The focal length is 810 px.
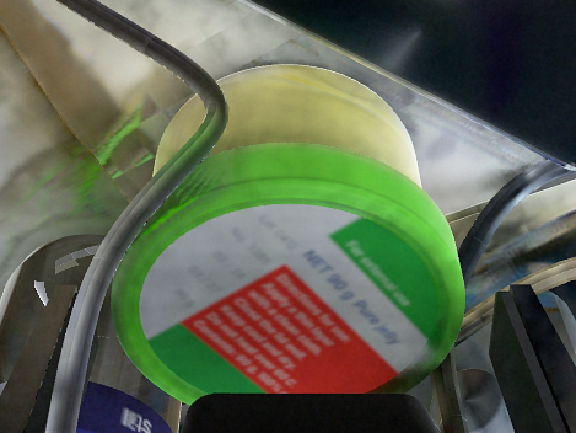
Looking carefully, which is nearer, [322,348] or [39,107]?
[322,348]

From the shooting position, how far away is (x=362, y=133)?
6.45 inches

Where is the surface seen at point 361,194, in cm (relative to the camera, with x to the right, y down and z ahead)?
(1.3, -0.4, 14.1)

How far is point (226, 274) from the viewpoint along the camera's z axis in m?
0.154

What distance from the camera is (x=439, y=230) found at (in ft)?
0.491

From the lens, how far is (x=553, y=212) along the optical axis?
0.687 feet

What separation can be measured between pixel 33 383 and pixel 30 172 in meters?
0.088

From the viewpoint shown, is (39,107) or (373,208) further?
(39,107)

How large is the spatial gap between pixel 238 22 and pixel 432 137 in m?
0.055

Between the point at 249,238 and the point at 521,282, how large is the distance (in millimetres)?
94

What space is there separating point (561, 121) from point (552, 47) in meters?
0.018

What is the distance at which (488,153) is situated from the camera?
197 mm

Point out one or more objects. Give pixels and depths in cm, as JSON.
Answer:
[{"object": "dark cable", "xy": [198, 145], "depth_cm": 12.2}]

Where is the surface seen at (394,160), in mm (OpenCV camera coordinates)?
(22, -11, 165)

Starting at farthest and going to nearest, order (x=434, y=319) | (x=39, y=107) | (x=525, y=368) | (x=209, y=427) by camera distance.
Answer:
(x=39, y=107) > (x=434, y=319) > (x=525, y=368) > (x=209, y=427)

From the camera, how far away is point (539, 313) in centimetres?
15.3

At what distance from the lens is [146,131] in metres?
0.192

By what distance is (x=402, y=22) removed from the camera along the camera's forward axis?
15.8 cm
